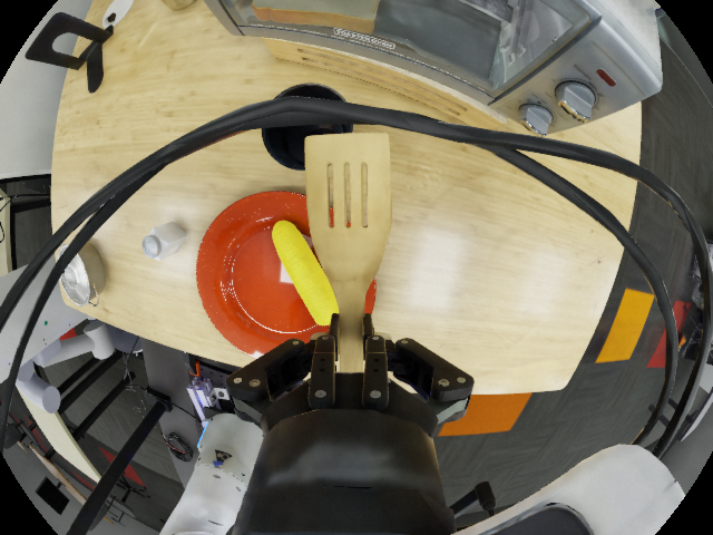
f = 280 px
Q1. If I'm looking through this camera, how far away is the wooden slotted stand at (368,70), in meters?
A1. 0.264

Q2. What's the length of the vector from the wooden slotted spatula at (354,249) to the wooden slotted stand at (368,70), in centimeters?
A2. 22.6

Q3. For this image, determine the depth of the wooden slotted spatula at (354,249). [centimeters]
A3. 19.5

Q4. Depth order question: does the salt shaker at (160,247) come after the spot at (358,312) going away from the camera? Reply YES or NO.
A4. YES

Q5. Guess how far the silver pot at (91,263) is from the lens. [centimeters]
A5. 33.4

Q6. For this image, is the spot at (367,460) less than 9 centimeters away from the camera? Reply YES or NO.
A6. YES

